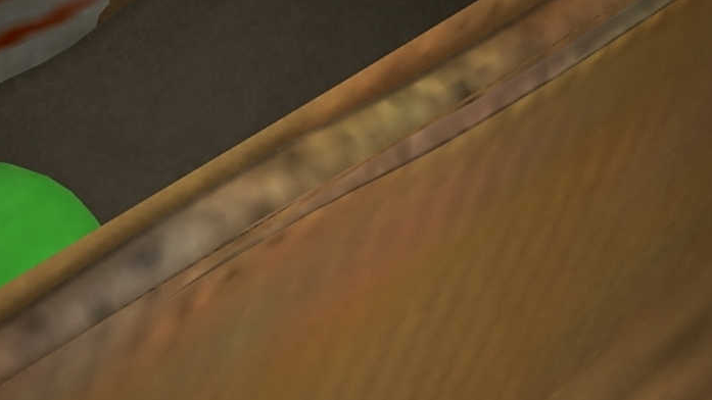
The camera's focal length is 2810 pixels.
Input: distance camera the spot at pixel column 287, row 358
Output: 0.352 m
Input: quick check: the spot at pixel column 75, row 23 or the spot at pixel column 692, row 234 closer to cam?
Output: the spot at pixel column 692, row 234
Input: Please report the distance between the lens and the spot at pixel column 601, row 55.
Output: 0.354 m
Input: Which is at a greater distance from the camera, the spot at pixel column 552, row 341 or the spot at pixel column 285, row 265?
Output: the spot at pixel column 552, row 341
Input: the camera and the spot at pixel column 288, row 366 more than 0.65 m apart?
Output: nope
